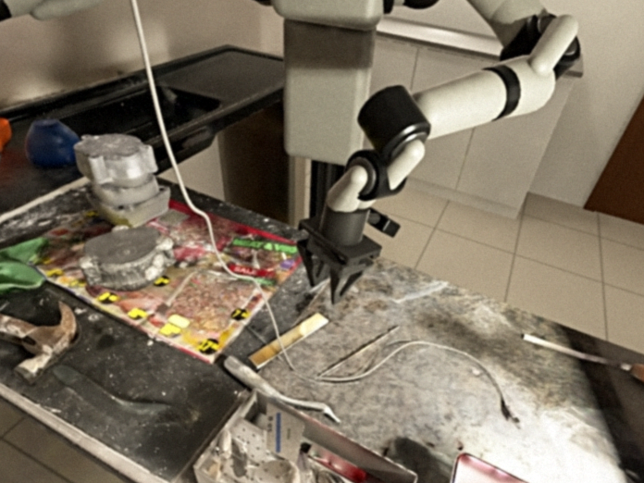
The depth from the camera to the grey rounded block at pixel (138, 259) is 25.1 in.
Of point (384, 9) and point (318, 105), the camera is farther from point (318, 105).
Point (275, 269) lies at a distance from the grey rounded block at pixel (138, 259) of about 8.4 in.
